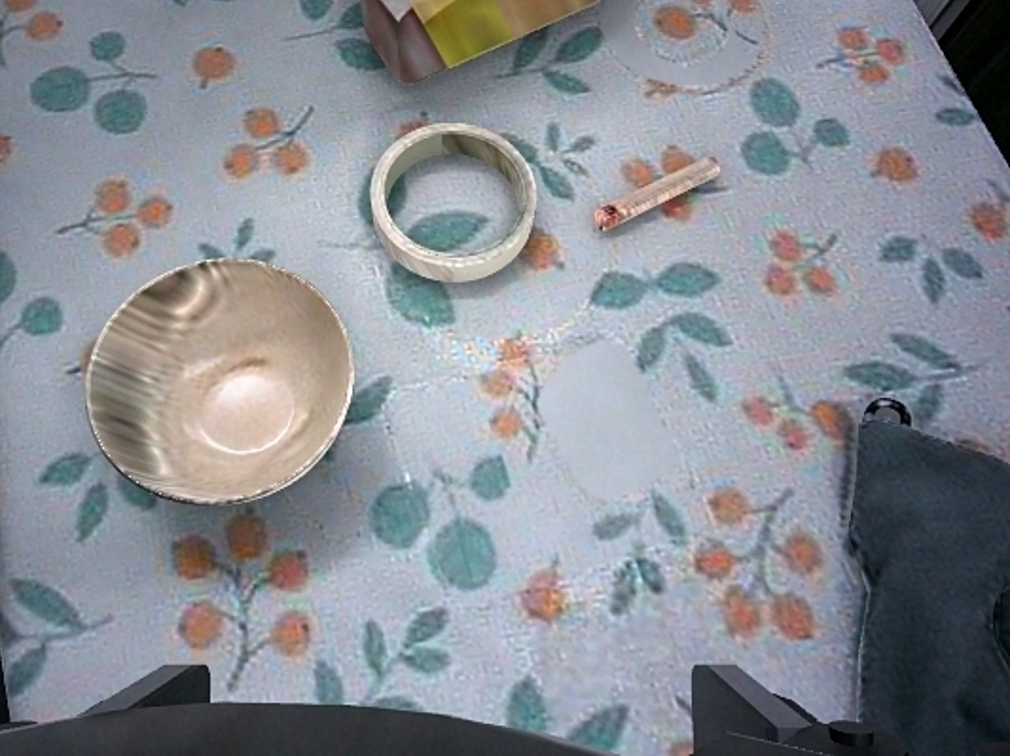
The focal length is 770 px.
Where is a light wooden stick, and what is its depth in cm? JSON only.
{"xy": [635, 201], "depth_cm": 44.3}
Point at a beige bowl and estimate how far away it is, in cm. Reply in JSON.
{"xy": [260, 364], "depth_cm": 40.2}
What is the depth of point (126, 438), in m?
0.354
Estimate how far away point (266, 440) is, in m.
0.389
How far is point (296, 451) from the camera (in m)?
0.382
